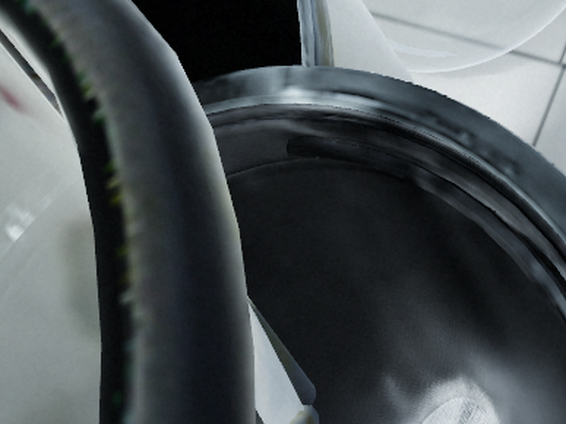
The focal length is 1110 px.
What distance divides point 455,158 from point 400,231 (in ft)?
0.104

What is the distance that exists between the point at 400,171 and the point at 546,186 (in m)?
0.028

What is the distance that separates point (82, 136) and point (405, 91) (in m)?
0.116

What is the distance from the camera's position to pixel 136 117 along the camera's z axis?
0.068m

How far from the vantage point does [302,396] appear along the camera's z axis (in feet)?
0.537

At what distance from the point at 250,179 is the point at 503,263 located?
5.2cm

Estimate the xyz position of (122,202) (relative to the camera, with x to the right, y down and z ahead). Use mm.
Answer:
(-10, -1, 66)

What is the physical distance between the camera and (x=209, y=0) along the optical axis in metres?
0.312

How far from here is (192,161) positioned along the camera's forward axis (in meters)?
0.069

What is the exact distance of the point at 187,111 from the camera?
0.072 metres

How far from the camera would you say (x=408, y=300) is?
9.34 inches

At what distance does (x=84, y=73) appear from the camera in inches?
2.81

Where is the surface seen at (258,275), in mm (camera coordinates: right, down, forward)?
(-5, 13, 234)

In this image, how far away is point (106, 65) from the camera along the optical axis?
0.071 metres

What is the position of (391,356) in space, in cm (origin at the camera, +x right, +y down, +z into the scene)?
(2.5, 3.3, 25.4)

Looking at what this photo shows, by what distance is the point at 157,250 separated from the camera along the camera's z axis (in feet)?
0.211
